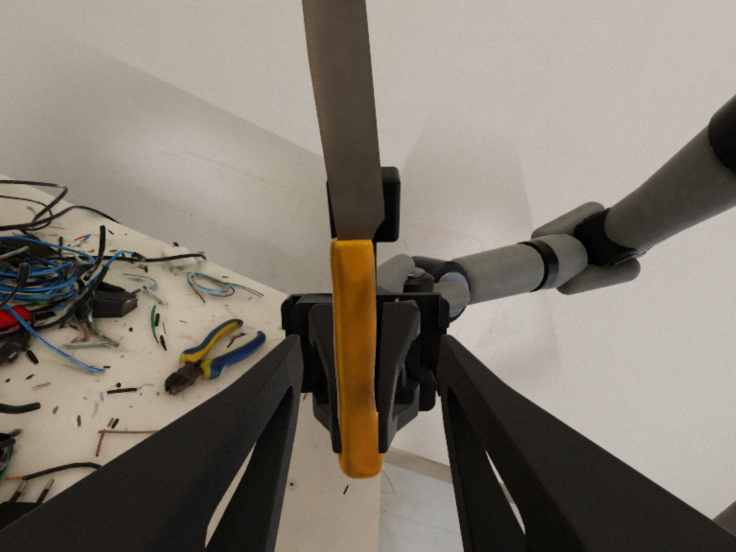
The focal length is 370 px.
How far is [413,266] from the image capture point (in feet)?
1.066

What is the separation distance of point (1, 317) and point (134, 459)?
42.9 cm

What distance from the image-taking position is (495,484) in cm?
8.9

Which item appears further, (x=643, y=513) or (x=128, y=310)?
(x=128, y=310)

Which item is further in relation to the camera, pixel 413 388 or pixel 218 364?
pixel 218 364

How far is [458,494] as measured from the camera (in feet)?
0.302

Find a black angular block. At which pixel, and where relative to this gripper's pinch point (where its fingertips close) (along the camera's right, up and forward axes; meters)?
[106, 301], offset (-0.285, -0.005, 0.305)

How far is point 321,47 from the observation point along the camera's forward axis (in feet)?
0.310

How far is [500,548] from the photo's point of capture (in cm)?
8.1

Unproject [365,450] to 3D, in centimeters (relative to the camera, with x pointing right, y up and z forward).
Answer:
(0.0, -6.7, 14.5)

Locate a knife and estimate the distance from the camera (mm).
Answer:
(347,119), 101 mm

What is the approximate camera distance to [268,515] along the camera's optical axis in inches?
3.40

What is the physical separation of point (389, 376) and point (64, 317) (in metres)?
0.402

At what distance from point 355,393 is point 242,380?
0.199 feet

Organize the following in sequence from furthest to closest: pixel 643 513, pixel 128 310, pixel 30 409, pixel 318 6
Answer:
pixel 128 310, pixel 30 409, pixel 318 6, pixel 643 513

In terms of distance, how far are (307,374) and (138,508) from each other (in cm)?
19.9

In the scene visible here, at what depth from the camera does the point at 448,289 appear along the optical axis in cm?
33.6

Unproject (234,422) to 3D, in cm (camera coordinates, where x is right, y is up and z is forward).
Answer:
(-2.3, -2.5, 6.5)

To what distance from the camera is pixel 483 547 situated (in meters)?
0.082
